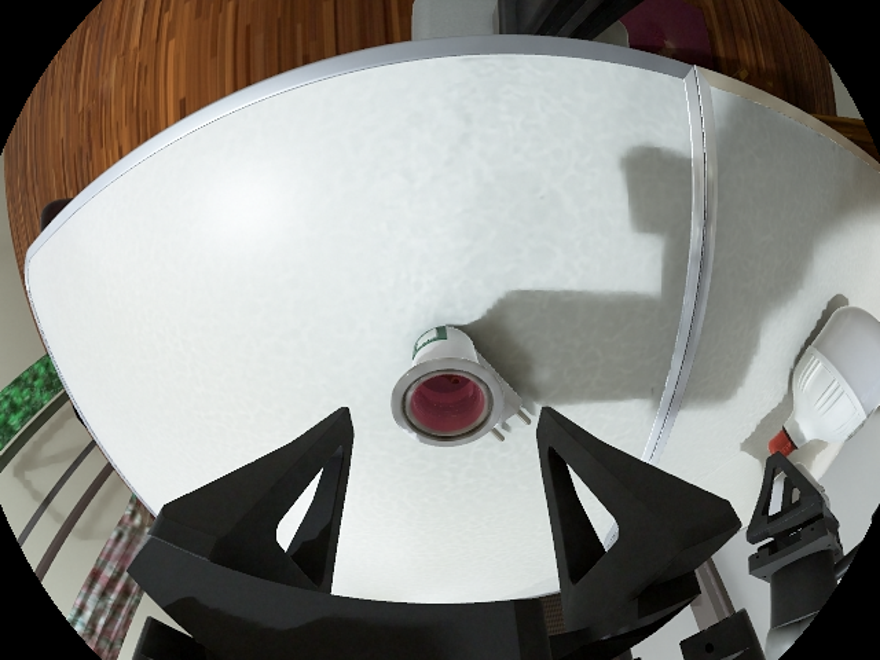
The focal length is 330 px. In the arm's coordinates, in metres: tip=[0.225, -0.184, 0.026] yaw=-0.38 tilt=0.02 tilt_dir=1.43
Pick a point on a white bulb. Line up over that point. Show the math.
White bulb: at (803, 382)
Going straight down, the gripper lands at: (444, 358)
Error right in the image ≈ 0.305 m
Error up in the image ≈ -0.026 m
Image right, in the arm's axes = (cos(yaw), sin(yaw)) = (cos(-0.38), sin(-0.38)) = (0.929, -0.371)
Image up, in the arm's axes = (-sin(yaw), cos(yaw)) = (0.371, 0.929)
Move = error right × image right + error up × image up = 0.305 × (0.929, -0.371) + (-0.026) × (0.371, 0.929) = (0.274, -0.137) m
Goal = tip + move = (0.225, -0.184) + (0.274, -0.137) = (0.499, -0.321) m
Distance to move = √(0.274² + (-0.137)²) = 0.306 m
Lined up before moving (within 0.02 m)? 0.306 ≥ 0.02, so no
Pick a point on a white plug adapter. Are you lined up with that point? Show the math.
White plug adapter: at (472, 399)
Going straight down, the gripper lands at: (444, 358)
Error right in the image ≈ 0.013 m
Error up in the image ≈ -0.013 m
Image right, in the arm's axes = (cos(yaw), sin(yaw)) = (cos(-0.38), sin(-0.38)) = (0.929, -0.371)
Image up, in the arm's axes = (-sin(yaw), cos(yaw)) = (0.371, 0.929)
Move = error right × image right + error up × image up = 0.013 × (0.929, -0.371) + (-0.013) × (0.371, 0.929) = (0.007, -0.017) m
Goal = tip + move = (0.225, -0.184) + (0.007, -0.017) = (0.232, -0.201) m
Distance to move = √(0.007² + (-0.017)²) = 0.018 m
Lined up (within 0.02 m)? 0.018 < 0.02, so yes
